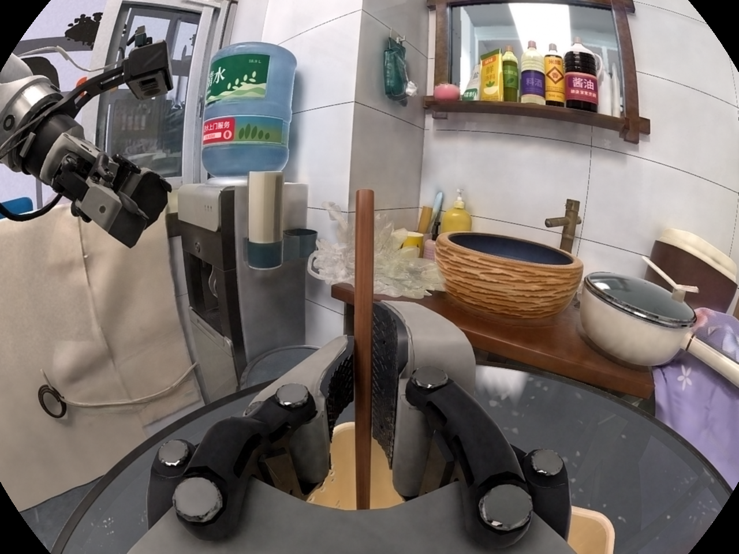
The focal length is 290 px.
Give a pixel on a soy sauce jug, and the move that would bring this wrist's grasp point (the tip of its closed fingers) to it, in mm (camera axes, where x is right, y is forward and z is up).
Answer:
(586, 97), offset (610, 430, 530)

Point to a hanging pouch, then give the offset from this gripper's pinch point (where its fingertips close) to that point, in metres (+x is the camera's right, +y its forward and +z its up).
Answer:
(405, 88), offset (0.109, 0.627, 0.592)

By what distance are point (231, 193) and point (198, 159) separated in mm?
403

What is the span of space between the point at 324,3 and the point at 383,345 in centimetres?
105.5

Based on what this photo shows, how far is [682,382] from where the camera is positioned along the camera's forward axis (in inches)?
11.97

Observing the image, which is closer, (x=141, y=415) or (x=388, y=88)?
(x=388, y=88)

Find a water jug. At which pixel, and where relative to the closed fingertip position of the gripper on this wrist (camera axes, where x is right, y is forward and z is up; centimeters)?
(256,123), offset (-29.2, 53.3, 42.8)

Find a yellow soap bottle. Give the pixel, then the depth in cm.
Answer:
(457,223), 92.3 cm

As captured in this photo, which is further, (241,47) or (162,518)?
(241,47)

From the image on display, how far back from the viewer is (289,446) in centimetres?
6.0

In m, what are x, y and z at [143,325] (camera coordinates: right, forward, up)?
(-0.748, 0.752, -0.162)

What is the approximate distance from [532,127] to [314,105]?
2.281ft

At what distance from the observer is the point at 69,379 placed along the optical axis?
535mm

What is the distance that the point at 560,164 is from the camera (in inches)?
29.23

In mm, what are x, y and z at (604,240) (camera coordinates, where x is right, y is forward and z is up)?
(748, 712, 117)

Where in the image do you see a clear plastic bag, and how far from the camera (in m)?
(409, 268), 0.680 m

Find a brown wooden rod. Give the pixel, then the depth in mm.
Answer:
(367,213), 108 mm

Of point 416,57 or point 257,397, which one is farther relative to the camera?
point 416,57

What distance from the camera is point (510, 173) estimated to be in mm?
851

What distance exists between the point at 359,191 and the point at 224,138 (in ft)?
2.384

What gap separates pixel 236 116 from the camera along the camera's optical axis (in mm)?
620

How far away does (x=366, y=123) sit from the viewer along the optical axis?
73.0 cm

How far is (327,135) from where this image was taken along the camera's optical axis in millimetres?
746
